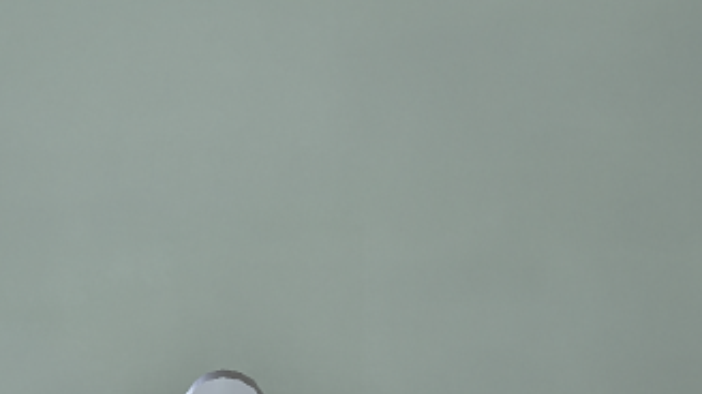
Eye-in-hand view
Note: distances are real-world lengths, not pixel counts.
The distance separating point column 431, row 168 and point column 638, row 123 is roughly 2.3 centimeters.
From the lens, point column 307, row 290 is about 15.4 centimeters away.
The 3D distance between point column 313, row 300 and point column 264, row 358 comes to 0.8 centimeters.
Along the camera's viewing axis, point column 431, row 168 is 15.6 centimeters out.
